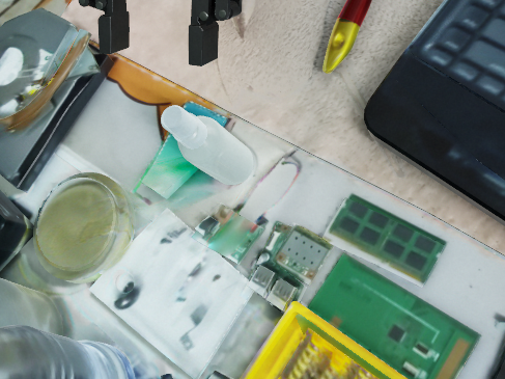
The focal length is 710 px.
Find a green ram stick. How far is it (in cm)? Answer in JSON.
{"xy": [393, 253], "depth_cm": 44.9}
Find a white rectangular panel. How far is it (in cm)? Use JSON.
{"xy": [153, 296], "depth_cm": 49.9}
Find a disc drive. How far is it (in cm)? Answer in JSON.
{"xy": [15, 105], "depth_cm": 60.1}
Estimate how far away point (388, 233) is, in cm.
45.5
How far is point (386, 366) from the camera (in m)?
0.41
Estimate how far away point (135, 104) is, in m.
0.57
